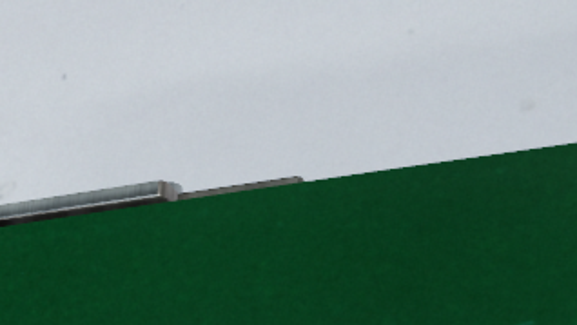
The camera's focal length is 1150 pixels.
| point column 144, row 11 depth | 403 mm |
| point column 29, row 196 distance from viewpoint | 385 mm |
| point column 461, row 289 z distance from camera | 244 mm |
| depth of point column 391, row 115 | 349 mm |
